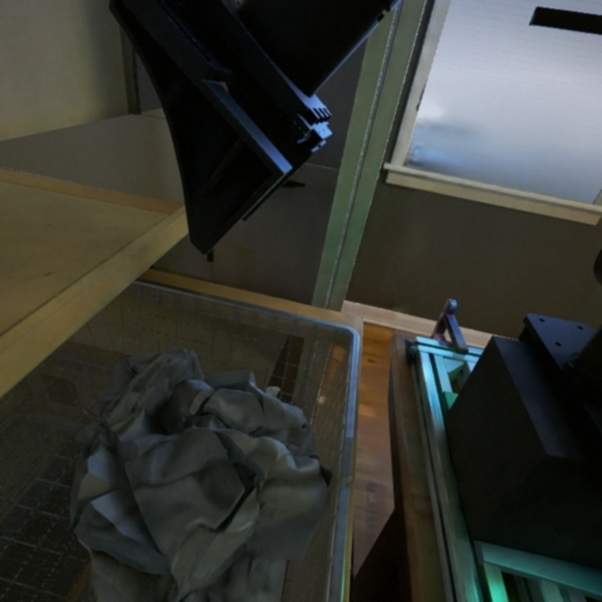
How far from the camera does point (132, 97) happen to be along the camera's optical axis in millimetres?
1035

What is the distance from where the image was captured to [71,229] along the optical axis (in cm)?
42.8

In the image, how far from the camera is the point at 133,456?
368 mm

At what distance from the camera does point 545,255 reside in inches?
69.46

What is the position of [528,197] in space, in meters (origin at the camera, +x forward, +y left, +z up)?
(1.603, -1.004, 0.460)

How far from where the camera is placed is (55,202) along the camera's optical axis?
485 mm

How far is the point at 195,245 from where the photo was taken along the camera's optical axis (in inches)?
8.66

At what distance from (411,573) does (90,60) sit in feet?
3.879

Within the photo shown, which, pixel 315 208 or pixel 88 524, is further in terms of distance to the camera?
pixel 315 208

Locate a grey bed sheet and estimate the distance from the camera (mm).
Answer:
[225,488], 311 mm

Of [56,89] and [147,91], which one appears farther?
[147,91]

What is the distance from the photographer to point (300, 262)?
1.959 metres

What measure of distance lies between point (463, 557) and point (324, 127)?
0.386 meters

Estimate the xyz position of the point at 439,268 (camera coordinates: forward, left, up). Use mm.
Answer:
(1904, -729, 170)

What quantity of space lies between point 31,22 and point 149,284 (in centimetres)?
61.6

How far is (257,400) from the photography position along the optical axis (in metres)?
0.412

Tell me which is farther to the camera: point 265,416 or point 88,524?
point 265,416

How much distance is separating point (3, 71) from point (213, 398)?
76.7 centimetres
